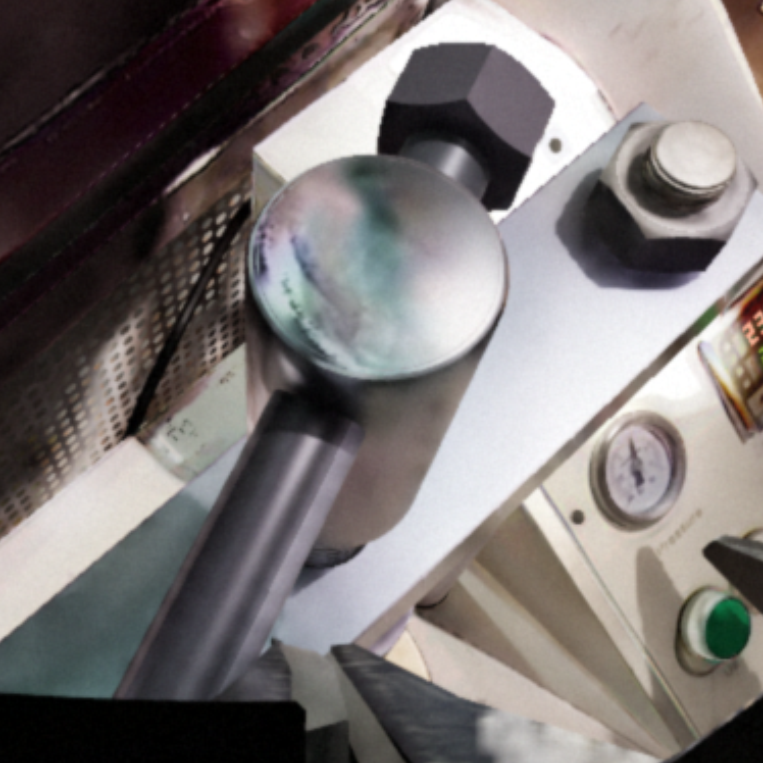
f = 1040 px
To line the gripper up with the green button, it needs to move seven inches right.
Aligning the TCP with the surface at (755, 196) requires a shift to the right.
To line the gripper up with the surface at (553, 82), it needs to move four inches right.
